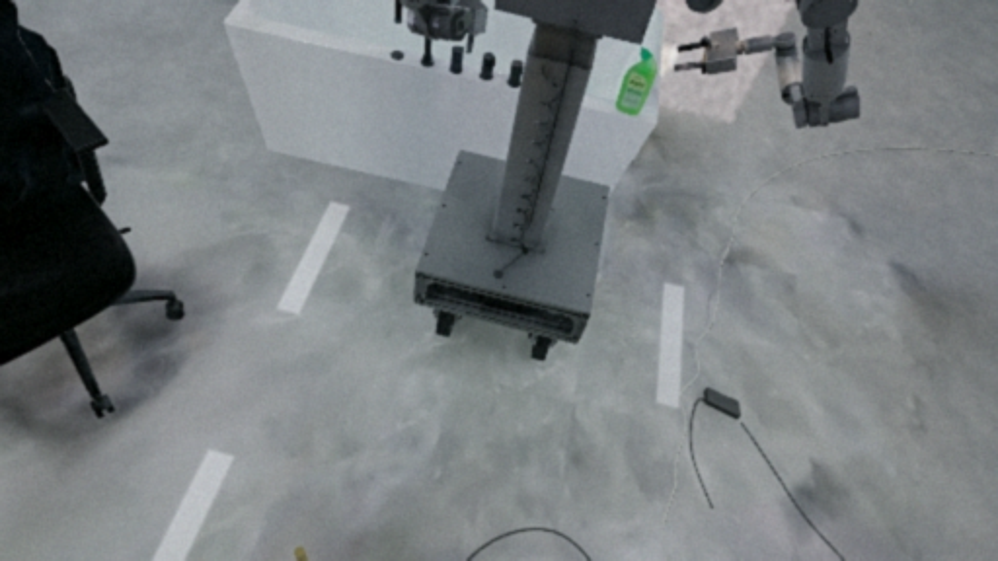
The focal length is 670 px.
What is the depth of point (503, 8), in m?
1.417
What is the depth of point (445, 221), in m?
2.026
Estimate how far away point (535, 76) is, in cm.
154.4
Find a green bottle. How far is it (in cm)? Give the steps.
Pixel: (632, 90)
Endpoints: (627, 112), (644, 60)
Span in pixels = sqrt((644 - 627)^2 + (112 - 60)^2) = 55 px
Real span: about 18.5 cm
Depth = focal length * real span / span in pixels = 670 * 18.5 / 55 = 225.4 cm
